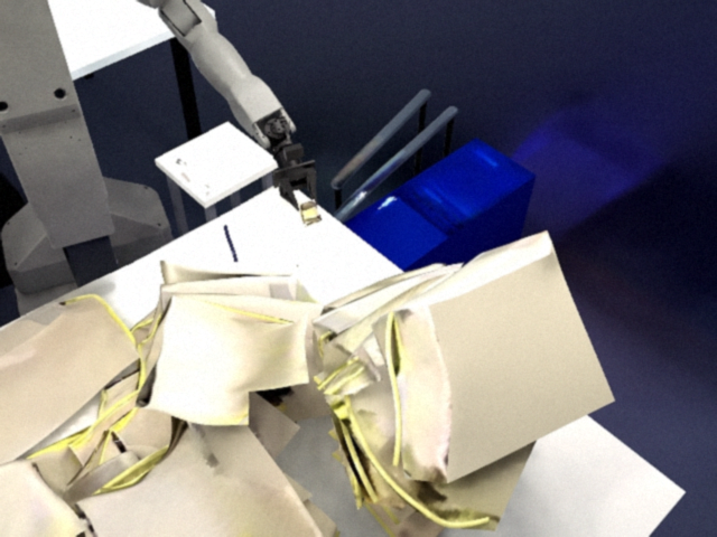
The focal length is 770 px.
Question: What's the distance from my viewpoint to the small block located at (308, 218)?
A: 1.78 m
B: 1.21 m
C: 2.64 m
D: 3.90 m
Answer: A: 1.78 m

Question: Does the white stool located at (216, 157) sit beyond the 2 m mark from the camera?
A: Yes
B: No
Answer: A: Yes

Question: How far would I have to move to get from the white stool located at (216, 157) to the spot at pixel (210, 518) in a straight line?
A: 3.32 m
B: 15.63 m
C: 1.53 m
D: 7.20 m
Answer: C: 1.53 m

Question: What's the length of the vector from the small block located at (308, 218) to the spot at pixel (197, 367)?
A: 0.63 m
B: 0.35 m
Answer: A: 0.63 m

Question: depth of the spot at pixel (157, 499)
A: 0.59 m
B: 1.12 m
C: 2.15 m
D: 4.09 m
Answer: B: 1.12 m

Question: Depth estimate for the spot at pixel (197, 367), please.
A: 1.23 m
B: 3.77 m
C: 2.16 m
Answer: A: 1.23 m

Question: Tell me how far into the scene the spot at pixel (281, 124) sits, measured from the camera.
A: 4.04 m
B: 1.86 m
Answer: B: 1.86 m

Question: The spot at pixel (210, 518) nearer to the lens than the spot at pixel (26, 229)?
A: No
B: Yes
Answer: B: Yes

